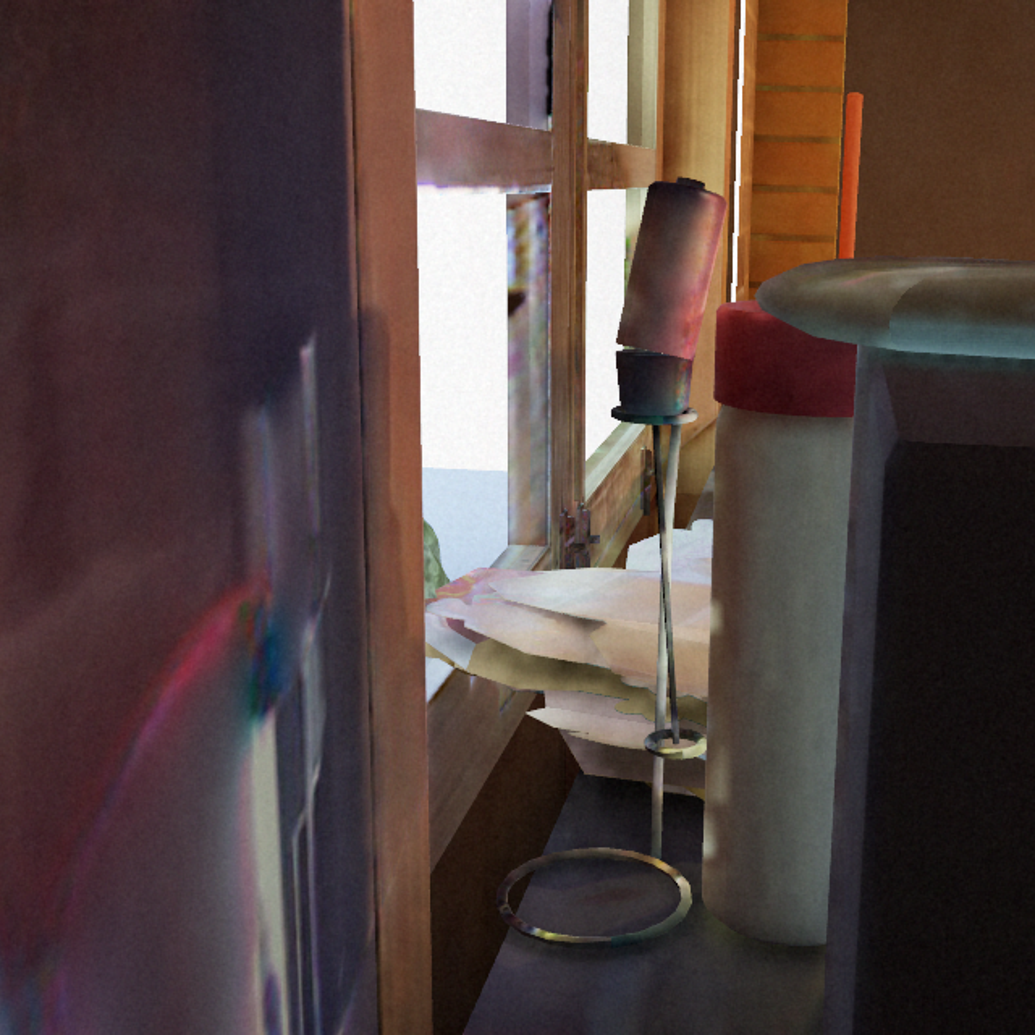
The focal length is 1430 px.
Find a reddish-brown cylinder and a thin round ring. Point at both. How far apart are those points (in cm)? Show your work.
Reddish-brown cylinder: pixel (663, 267), depth: about 48.1 cm
Thin round ring: pixel (531, 933), depth: about 49.6 cm
Offset in the image plane: about 23.3 cm
Depth offset = 49.6 - 48.1 = 1.5 cm
Total distance = sqrt(offset in the image plane^2 + depth offset^2) = sqrt(23.3^2 + 1.5^2) = 23.3 cm
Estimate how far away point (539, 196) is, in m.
1.062
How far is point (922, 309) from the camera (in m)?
0.279
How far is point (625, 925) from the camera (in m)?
0.509
